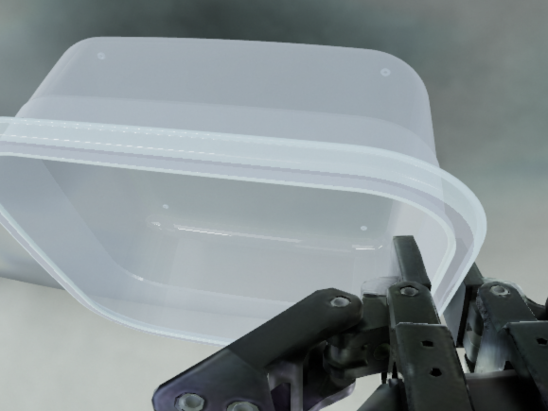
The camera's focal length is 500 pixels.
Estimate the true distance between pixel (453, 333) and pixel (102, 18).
They're about 0.147 m apart.
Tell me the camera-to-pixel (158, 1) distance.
The camera is 0.136 m from pixel (158, 1).
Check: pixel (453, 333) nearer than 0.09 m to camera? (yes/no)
no
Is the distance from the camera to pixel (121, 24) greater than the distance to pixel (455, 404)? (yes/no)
yes
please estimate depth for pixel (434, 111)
Maybe 0.155 m.
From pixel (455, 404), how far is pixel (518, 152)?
Looks like 0.118 m.
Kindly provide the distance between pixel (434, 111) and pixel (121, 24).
0.106 m or so.
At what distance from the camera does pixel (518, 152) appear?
Around 0.163 m.
